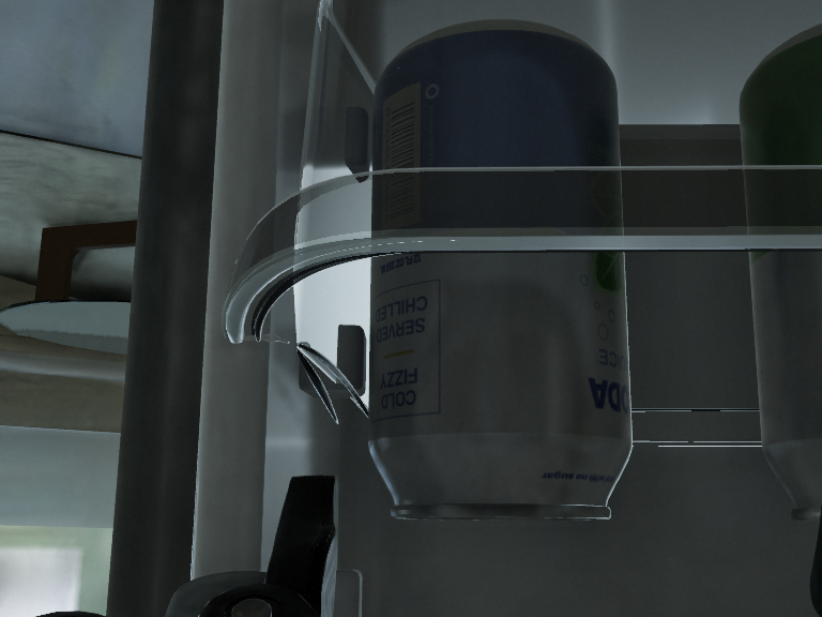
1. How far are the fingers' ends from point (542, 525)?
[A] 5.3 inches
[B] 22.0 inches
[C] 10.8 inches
A
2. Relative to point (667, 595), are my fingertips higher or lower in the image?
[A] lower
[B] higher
B
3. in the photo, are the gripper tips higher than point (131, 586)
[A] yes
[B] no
A
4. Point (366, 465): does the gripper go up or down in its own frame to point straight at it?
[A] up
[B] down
B
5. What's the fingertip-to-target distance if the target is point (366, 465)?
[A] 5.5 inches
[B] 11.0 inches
A
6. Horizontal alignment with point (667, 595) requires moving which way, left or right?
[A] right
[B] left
A
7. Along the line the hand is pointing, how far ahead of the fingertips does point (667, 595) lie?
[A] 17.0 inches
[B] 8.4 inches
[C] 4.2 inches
C
